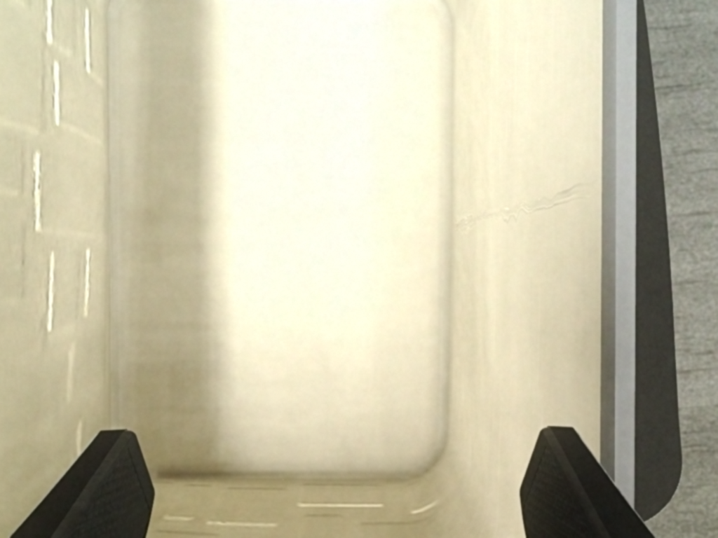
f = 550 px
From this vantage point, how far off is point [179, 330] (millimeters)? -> Around 342mm.
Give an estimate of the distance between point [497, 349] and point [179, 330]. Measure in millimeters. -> Around 200mm.
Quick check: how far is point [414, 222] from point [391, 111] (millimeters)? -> Around 69mm.
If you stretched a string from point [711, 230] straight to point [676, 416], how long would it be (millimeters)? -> Around 900mm.
